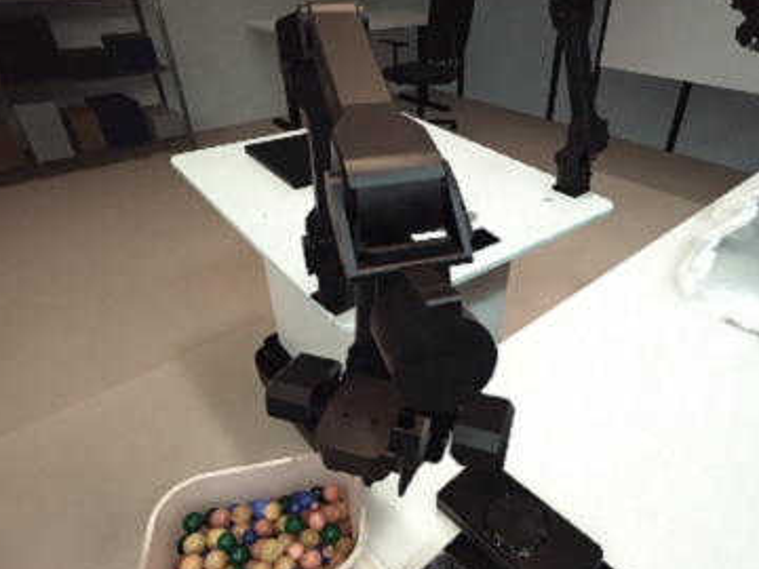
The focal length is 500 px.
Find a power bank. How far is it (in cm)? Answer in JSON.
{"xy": [523, 530], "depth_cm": 44.0}
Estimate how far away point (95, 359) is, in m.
1.735
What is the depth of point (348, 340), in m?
1.092
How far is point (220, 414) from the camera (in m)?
1.542
